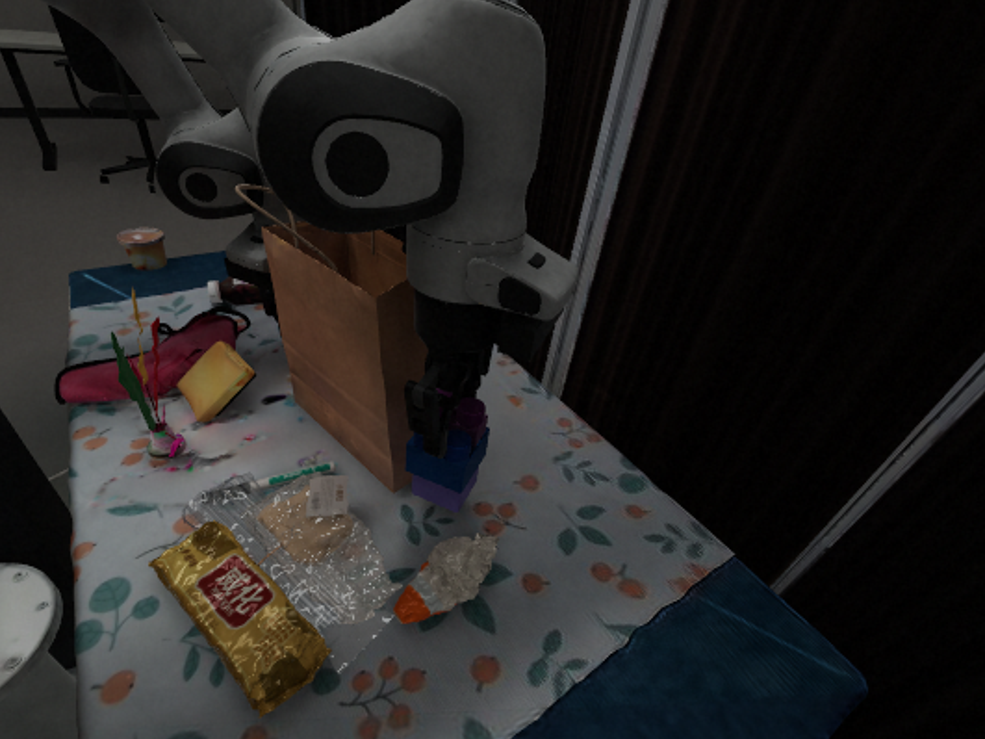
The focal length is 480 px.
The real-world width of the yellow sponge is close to 9.4 cm.
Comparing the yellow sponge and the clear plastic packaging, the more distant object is the yellow sponge.
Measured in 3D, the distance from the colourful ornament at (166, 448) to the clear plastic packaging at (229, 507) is 15.0 cm.
